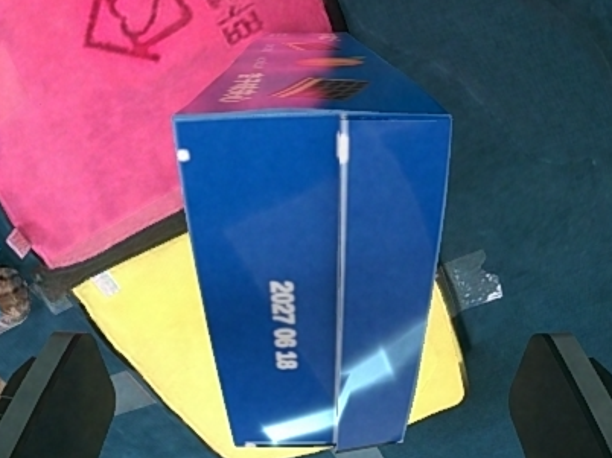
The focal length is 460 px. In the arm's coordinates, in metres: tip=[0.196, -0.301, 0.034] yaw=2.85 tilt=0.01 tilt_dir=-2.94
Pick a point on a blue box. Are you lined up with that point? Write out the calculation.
Blue box: pixel (346, 162)
Going straight down, the gripper lands at: (311, 305)
Error right in the image ≈ 0.007 m
Error up in the image ≈ 0.033 m
Image right, in the arm's axes = (cos(yaw), sin(yaw)) = (cos(2.85), sin(2.85)) = (-0.958, 0.287)
Image up, in the arm's axes = (-sin(yaw), cos(yaw)) = (-0.287, -0.958)
Move = error right × image right + error up × image up = 0.007 × (-0.958, 0.287) + 0.033 × (-0.287, -0.958) = (-0.016, -0.030) m
New position = tip + move = (0.196, -0.301) + (-0.016, -0.030) = (0.180, -0.331) m
Distance to move = √((-0.016)² + (-0.030)²) = 0.034 m
Lined up (within 0.02 m)? 0.034 ≥ 0.02, so no
